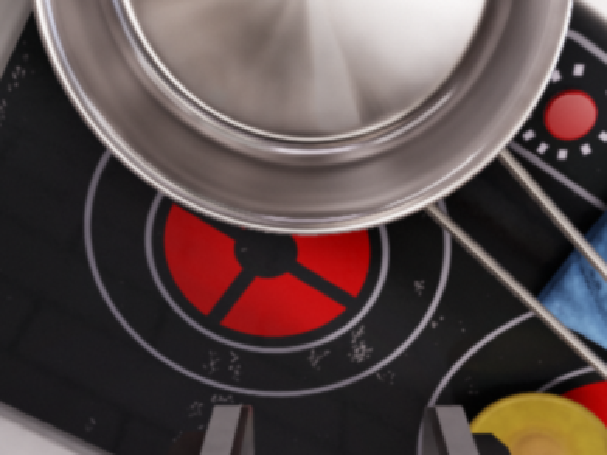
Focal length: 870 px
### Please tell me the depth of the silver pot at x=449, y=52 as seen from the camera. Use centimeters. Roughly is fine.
approximately 19 cm

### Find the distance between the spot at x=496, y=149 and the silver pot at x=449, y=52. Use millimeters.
approximately 31 mm

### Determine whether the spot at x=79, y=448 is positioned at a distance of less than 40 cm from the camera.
yes

